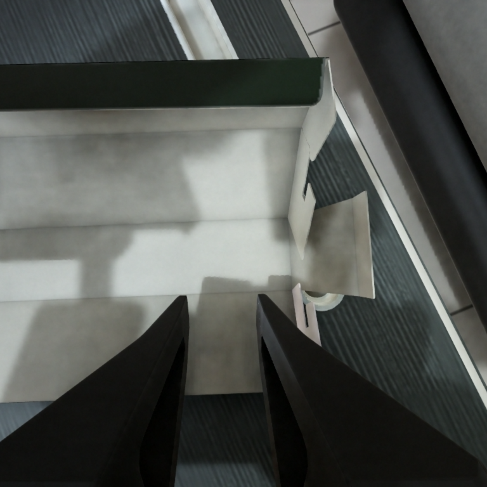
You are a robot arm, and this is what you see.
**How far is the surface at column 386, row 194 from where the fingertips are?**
~9.2 cm

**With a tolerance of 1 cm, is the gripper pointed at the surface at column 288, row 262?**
Nope

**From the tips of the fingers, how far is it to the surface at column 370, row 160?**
~9.6 cm

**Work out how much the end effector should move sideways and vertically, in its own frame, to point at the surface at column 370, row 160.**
6.7 cm right, 3.9 cm up

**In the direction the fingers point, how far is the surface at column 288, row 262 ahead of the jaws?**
~2.8 cm

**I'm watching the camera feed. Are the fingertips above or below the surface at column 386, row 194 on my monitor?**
Below

